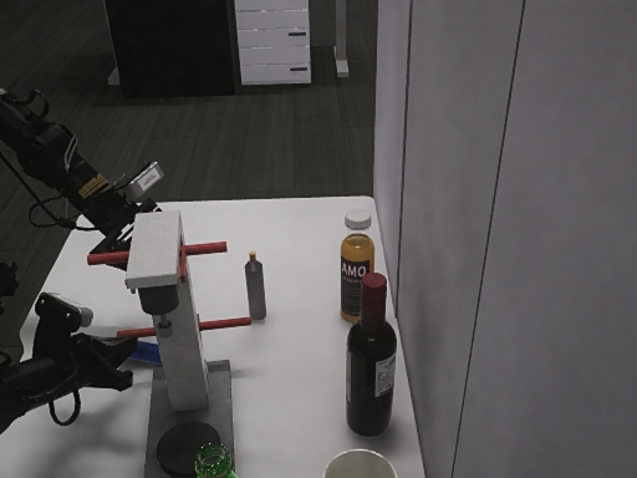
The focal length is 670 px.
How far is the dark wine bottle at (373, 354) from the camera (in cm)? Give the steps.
Real size ≈ 6.0 cm
Edge pixels: (346, 354), (395, 354)
Size in pixels = 395 - 346 = 49 px
Depth = focal length × real size / size in pixels = 670 × 6.0 / 49 = 82.0 cm
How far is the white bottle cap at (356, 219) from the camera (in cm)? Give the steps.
Real size ≈ 3.9 cm
Edge pixels: (344, 219), (371, 219)
Size in pixels = 371 - 344 = 27 px
Depth = focal length × real size / size in pixels = 670 × 3.9 / 27 = 96.8 cm
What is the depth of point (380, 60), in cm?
118.6
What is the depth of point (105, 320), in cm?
108.7
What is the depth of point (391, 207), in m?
1.076
